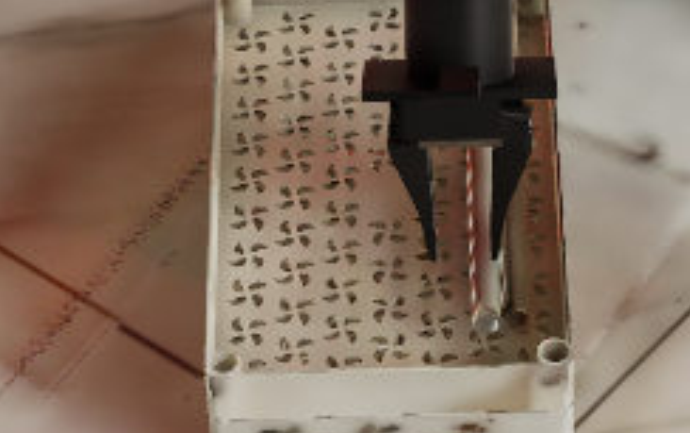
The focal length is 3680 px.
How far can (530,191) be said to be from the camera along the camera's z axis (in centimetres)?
203.7

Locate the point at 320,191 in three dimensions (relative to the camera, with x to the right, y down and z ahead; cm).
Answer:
(-1.3, -1.4, 204.3)

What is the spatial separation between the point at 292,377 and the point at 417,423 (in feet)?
0.243

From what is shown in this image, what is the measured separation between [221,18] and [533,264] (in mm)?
259

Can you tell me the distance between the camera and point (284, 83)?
7.074 ft

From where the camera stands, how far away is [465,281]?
6.531ft

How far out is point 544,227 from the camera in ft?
6.616

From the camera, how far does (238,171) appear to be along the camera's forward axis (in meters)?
2.107

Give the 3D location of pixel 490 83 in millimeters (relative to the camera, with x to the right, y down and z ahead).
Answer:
(76, -69, 1916)

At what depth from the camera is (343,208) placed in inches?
80.12

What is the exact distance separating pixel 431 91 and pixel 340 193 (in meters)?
0.150

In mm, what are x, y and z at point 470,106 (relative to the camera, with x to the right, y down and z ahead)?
(63, -55, 1843)

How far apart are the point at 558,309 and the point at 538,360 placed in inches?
2.85

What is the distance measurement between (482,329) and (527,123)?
0.122 meters

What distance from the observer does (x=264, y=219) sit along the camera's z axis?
203.0 centimetres

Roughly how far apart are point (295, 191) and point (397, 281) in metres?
0.090

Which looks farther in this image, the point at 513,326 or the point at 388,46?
the point at 388,46

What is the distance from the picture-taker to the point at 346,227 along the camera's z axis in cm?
202.3

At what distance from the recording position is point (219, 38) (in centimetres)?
209.6
